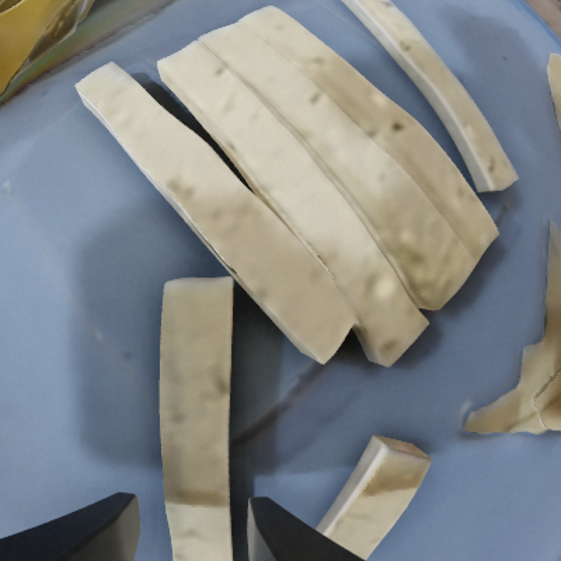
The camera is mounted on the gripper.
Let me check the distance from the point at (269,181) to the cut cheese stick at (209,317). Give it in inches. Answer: 1.3 in
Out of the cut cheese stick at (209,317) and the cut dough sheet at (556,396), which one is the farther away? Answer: The cut dough sheet
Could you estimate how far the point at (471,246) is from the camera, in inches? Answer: 3.2 in
